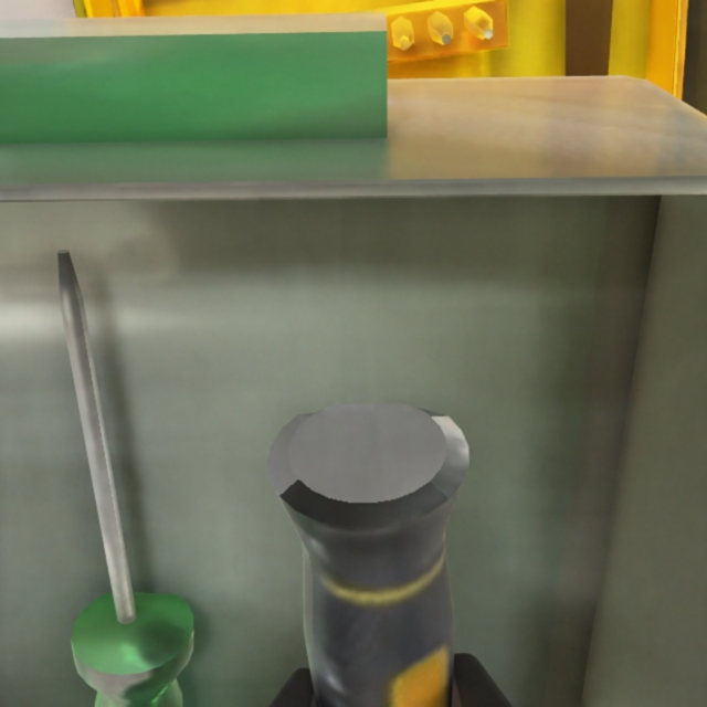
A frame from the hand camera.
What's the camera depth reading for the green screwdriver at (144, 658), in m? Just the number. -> 0.142
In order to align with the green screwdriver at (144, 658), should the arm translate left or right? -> left
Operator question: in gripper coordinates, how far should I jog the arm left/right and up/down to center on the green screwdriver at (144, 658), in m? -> left: 0.041, then down: 0.018
